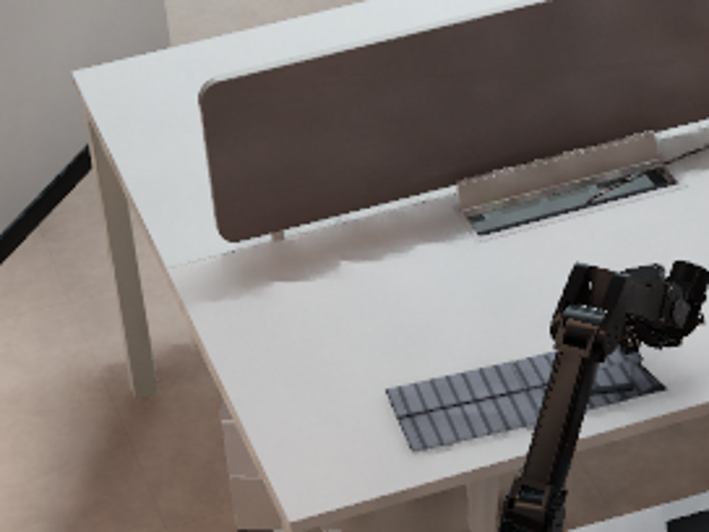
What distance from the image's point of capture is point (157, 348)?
5.411 meters

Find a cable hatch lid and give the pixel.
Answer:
(561, 181)

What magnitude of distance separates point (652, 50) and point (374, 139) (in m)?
0.516

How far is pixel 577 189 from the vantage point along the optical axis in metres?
4.449

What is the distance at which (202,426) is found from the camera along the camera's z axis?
5.188 meters

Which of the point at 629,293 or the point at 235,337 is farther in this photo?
the point at 235,337

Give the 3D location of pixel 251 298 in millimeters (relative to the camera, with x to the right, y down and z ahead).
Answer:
(-171, 54, 4258)

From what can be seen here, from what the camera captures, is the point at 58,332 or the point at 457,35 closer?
the point at 457,35

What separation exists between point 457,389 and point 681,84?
0.813 m

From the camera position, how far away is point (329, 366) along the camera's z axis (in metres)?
4.093

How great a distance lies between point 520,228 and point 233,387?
0.609 m

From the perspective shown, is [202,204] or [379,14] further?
[379,14]

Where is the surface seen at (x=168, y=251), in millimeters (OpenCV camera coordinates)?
(-318, -25, 4387)

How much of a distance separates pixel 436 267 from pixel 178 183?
54.4 cm

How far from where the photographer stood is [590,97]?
443.1cm

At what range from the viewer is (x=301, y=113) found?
4253 millimetres

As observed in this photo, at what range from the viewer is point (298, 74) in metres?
4.209

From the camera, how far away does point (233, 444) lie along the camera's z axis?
426.5cm
